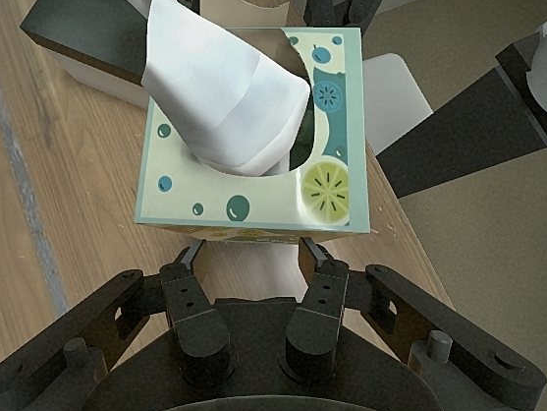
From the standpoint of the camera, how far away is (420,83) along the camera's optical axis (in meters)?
1.46

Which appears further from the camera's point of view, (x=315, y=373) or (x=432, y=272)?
(x=432, y=272)

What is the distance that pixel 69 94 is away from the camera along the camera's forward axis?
0.997 feet

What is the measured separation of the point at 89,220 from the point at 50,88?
21.3 centimetres

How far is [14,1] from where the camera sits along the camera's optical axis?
1.062 feet

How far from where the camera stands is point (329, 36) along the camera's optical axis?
12.6cm

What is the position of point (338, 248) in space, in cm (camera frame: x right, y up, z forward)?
(8.1, -5.9, 30.5)

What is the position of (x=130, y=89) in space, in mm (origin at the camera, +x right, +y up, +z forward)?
(-189, 147, 275)

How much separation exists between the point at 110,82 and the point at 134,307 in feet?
1.03

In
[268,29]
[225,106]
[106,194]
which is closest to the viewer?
[225,106]

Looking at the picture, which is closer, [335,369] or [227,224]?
[335,369]

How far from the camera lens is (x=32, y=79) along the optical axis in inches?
11.90

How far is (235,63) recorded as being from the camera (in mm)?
76

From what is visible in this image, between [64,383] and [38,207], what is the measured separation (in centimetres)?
34.6

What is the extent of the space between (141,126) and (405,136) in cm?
57.2

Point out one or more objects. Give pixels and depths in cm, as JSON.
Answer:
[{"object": "white tissue", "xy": [251, 104], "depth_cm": 8.7}]

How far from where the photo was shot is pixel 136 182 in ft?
0.95

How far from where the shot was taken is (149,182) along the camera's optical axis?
10.3cm
